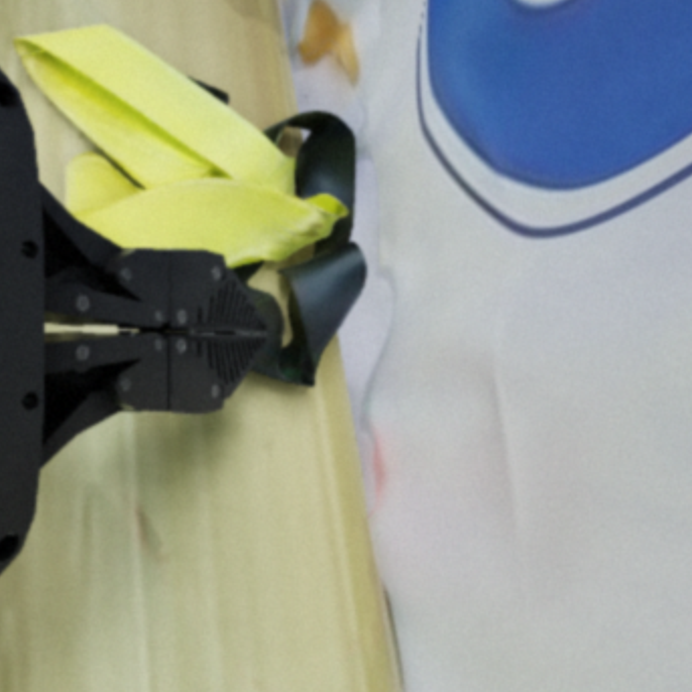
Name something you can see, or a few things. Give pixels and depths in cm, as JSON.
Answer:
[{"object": "yellow resistance band", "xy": [140, 101], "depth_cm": 25.9}]

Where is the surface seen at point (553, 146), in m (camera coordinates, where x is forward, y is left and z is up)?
(0.168, -0.096, 0.087)

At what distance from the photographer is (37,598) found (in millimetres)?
198

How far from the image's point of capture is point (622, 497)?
11.8 cm

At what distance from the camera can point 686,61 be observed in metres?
0.122

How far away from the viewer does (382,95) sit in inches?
12.12

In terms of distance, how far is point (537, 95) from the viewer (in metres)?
0.167

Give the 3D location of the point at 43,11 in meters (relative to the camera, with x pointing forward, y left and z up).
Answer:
(0.288, 0.170, 0.201)

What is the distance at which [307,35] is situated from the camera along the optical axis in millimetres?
358

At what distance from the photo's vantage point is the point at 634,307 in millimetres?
124

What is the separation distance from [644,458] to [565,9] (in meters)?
0.167

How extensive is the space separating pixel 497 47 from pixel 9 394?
0.699 ft

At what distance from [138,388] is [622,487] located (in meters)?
0.148

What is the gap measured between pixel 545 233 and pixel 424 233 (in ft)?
0.270

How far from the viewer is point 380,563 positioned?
0.828 ft
